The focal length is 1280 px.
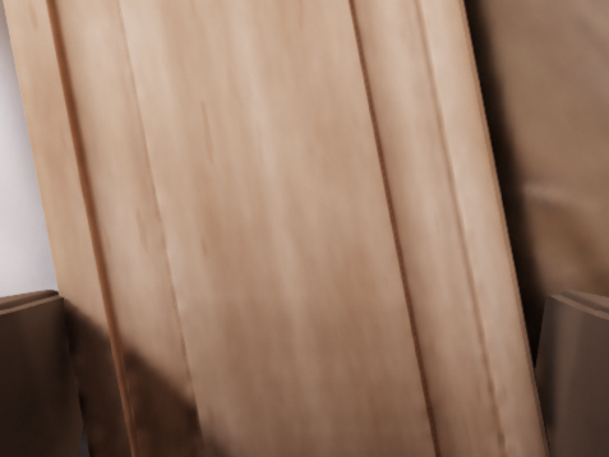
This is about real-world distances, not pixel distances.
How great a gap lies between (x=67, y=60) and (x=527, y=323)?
0.159 feet

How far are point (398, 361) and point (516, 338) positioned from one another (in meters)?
0.010

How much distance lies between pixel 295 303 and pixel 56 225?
21 mm

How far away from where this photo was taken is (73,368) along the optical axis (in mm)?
110

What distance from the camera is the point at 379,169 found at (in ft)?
0.360

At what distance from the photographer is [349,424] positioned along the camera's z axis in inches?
4.28

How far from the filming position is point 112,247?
11.2 cm

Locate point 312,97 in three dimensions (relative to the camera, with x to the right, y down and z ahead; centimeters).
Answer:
(0.1, -1.1, 11.0)

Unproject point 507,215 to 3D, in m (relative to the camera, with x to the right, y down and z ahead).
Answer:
(0.019, -0.001, 0.121)

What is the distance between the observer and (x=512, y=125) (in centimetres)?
12.1

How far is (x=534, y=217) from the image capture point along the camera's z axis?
0.121 m

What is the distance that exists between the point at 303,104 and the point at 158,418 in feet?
0.098

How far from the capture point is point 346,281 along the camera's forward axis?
0.109 meters

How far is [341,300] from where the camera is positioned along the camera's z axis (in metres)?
0.109

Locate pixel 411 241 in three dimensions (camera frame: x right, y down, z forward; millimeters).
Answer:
(9, 1, 111)

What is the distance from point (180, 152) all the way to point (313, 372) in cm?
2.2

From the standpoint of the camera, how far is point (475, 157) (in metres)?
0.110
